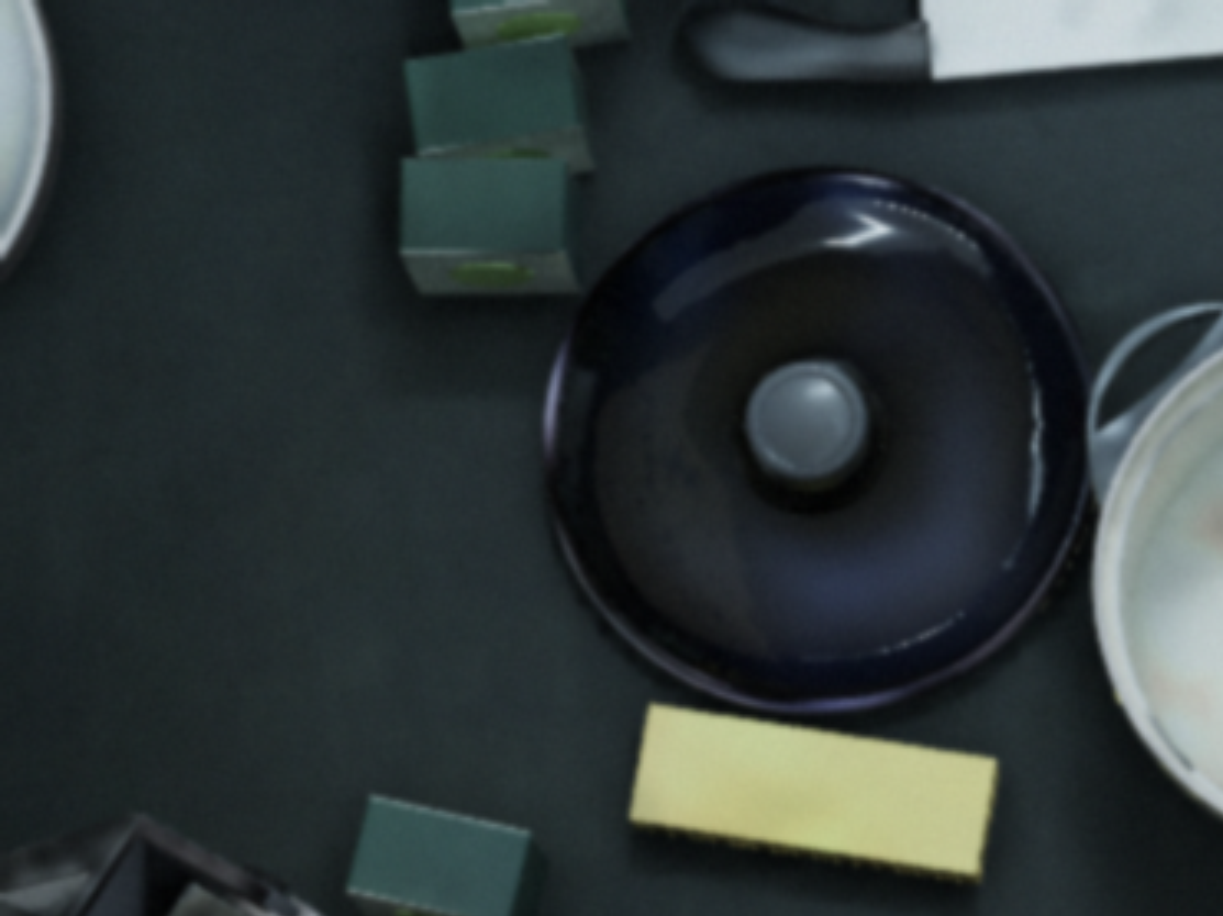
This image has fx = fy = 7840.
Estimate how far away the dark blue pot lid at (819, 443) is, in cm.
172.2
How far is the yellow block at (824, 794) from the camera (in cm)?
168.8
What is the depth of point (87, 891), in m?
1.26
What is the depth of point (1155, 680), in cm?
169.3
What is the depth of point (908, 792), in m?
1.69
